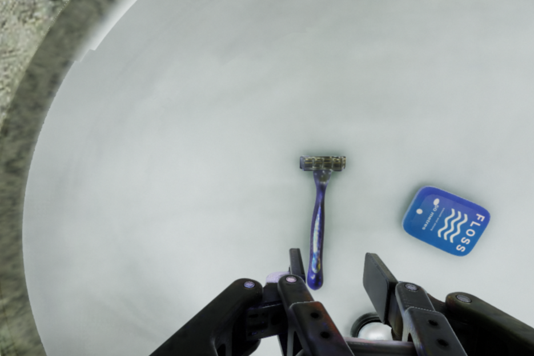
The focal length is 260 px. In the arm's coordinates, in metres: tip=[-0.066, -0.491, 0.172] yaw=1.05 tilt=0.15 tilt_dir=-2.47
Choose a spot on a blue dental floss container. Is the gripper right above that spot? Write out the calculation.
Blue dental floss container: pixel (454, 215)
Where the gripper would land: (328, 229)
Gap right in the picture: about 0.093 m
Gap up in the picture: about 0.027 m
Picture right, in the arm's axes = (cos(yaw), sin(yaw)) = (cos(1.05), sin(1.05)) = (0.498, 0.867)
Picture up, in the arm's axes = (-sin(yaw), cos(yaw)) = (-0.867, 0.498)
Move = gap right * picture right + gap up * picture up = 0.093 * (0.498, 0.867) + 0.027 * (-0.867, 0.498) = (0.023, 0.094) m
New position = tip + move = (-0.066, -0.491) + (0.023, 0.094) = (-0.043, -0.397) m
Length of the move = sqrt(0.023^2 + 0.094^2) = 0.097 m
Lined up (within 0.02 m)? 0.097 >= 0.02, so no
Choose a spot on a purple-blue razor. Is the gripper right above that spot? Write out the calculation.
Purple-blue razor: pixel (324, 175)
Where the gripper would land: (328, 229)
Gap right in the picture: about -0.007 m
Gap up in the picture: about 0.052 m
Picture right, in the arm's axes = (cos(yaw), sin(yaw)) = (cos(1.05), sin(1.05)) = (0.498, 0.867)
Picture up, in the arm's axes = (-sin(yaw), cos(yaw)) = (-0.867, 0.498)
Move = gap right * picture right + gap up * picture up = -0.007 * (0.498, 0.867) + 0.052 * (-0.867, 0.498) = (-0.049, 0.020) m
New position = tip + move = (-0.066, -0.491) + (-0.049, 0.020) = (-0.115, -0.471) m
Length of the move = sqrt((-0.049)^2 + 0.020^2) = 0.053 m
Lined up (within 0.02 m)? 0.053 >= 0.02, so no
